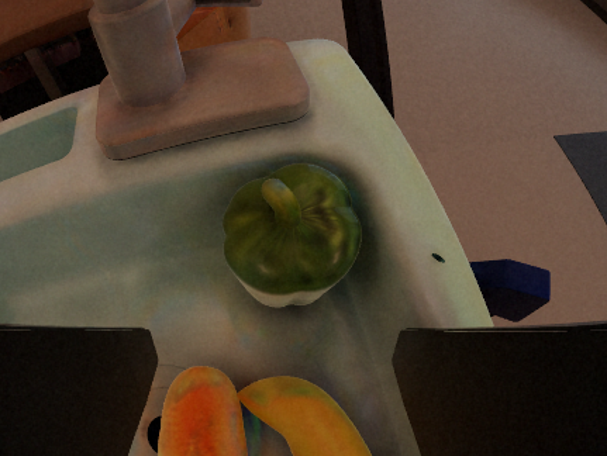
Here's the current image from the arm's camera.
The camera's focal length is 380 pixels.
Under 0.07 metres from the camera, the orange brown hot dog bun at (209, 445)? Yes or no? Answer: no
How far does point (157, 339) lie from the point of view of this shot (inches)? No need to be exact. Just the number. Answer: 6
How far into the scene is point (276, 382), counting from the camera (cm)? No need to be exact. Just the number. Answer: 13
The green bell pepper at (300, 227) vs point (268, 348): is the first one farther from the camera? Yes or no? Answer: no
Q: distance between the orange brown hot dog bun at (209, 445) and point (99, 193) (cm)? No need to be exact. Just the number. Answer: 10
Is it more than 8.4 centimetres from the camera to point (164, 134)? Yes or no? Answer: yes
